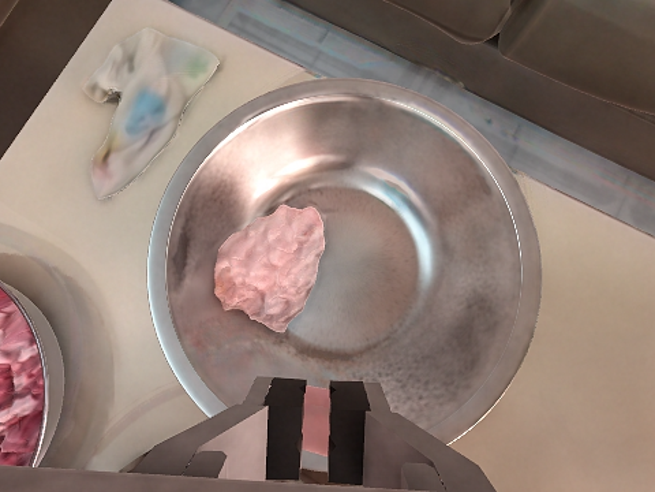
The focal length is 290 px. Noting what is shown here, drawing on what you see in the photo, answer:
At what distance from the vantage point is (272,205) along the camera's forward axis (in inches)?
11.41

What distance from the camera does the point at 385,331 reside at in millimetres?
278

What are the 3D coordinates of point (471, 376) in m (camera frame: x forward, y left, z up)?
(0.212, -0.104, -0.095)

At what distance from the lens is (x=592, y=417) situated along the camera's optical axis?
273mm

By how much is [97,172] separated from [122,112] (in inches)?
2.67

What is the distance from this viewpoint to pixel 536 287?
0.687ft

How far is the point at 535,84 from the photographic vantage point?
641mm

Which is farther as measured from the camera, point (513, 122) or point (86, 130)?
point (513, 122)

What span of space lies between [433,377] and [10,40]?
988 mm

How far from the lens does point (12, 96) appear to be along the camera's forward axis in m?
0.62

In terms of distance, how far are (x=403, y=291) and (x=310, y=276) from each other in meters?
0.09

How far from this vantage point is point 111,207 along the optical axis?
0.29 meters

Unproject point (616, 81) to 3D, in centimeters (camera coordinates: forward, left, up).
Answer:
(48.6, -47.0, 26.9)

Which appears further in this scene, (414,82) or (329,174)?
(414,82)

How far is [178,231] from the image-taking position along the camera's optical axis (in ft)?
0.72

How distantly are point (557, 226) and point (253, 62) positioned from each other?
36.5 centimetres

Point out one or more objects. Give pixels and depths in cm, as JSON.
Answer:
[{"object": "crumpled cloth", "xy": [179, 69], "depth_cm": 30.1}]

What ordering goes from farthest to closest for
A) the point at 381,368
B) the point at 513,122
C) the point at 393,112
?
the point at 513,122 > the point at 381,368 > the point at 393,112
